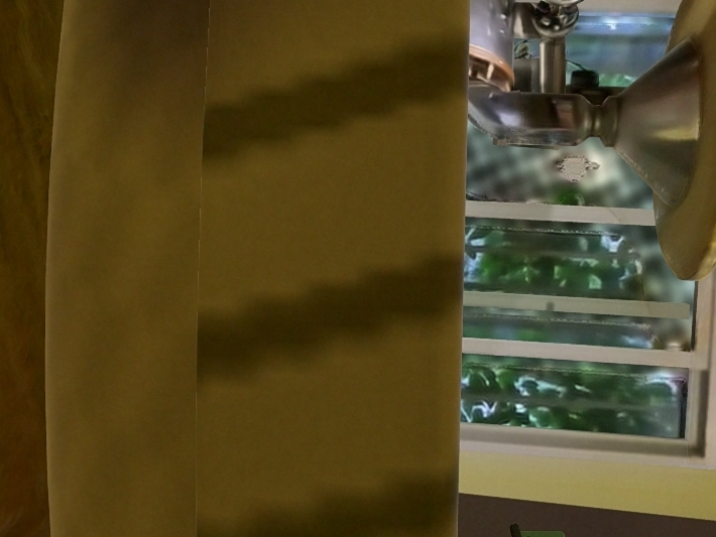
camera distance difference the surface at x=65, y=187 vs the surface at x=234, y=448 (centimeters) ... 2.1
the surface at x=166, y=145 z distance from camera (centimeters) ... 8.6
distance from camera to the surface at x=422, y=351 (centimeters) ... 7.6
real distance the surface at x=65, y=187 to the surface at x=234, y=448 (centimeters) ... 4.0
